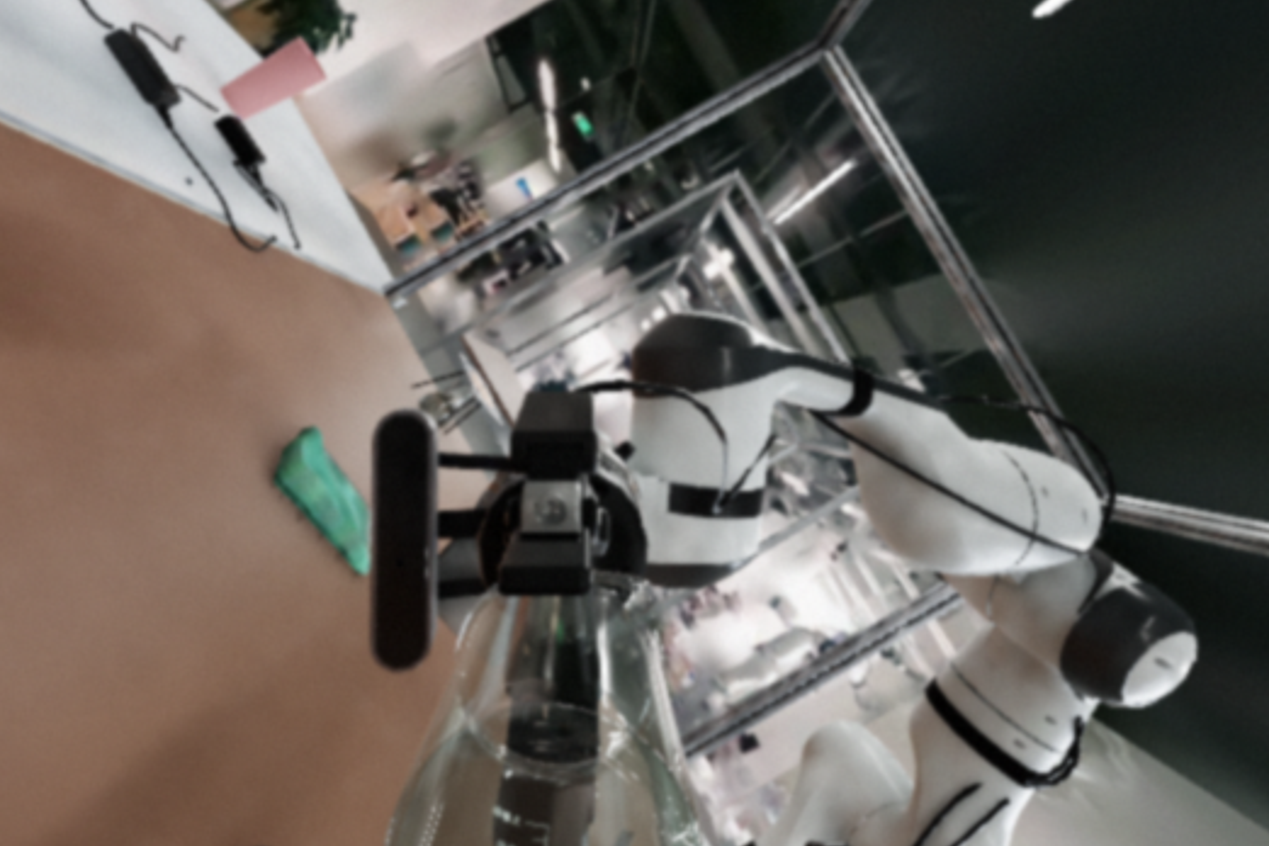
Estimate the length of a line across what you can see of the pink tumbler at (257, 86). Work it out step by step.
True size ~ 17.8 cm
Endpoints: (226, 102), (315, 57)
Size in the image = sqrt((315 - 226)**2 + (102 - 57)**2) = 100 px
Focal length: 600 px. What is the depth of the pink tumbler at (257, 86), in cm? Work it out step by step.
Distance = focal length * true size / size in the image = 600 * 17.8 / 100 = 106.8 cm
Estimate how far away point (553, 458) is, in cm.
18.2
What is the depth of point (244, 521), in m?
0.490
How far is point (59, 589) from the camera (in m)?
0.320
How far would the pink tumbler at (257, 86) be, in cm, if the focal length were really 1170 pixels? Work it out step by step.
Distance = focal length * true size / size in the image = 1170 * 17.8 / 100 = 208.3 cm
